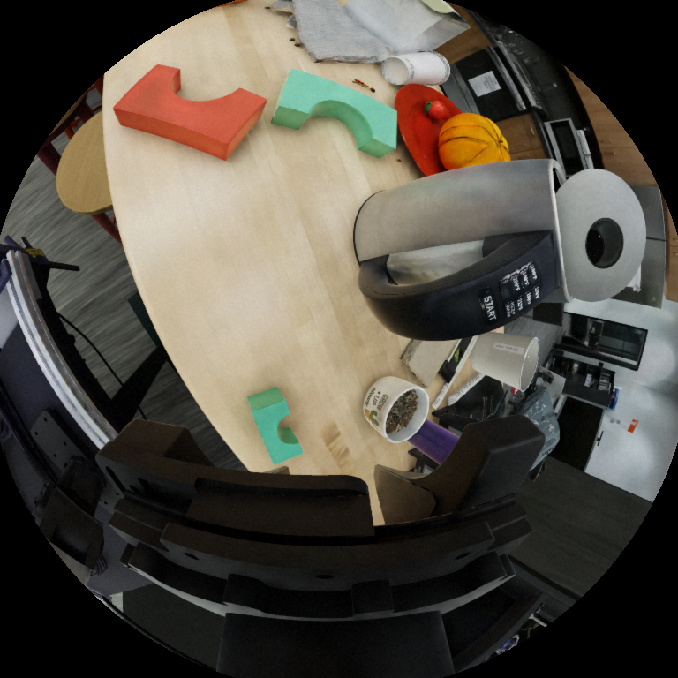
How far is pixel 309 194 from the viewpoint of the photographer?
236 millimetres

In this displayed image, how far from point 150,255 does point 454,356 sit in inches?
17.76

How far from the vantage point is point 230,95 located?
0.137 meters

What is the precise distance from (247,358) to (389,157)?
322 mm

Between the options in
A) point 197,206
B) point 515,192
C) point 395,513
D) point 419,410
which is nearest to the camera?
point 395,513

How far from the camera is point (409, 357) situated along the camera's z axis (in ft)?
1.102

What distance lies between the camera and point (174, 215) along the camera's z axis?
6.99 inches

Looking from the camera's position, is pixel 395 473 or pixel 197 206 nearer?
pixel 395 473

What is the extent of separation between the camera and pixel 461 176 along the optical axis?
0.151 meters

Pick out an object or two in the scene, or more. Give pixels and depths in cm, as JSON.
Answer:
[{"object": "large green block", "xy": [303, 101], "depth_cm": 17.0}, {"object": "small green block", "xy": [271, 415], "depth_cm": 22.8}, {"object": "electric kettle", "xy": [430, 232], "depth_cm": 17.9}, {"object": "white container", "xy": [403, 401], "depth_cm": 31.5}, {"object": "red block", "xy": [222, 124], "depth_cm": 14.6}]

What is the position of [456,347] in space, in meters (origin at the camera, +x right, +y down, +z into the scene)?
(0.200, 0.014, 0.382)

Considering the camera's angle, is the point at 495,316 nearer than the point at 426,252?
Yes

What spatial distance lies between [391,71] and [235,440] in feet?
1.938

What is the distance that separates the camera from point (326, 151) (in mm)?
232

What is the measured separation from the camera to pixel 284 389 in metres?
0.269

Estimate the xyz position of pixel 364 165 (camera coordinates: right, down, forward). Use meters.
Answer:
(0.032, -0.222, 0.257)

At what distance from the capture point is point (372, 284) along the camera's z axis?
0.193 meters
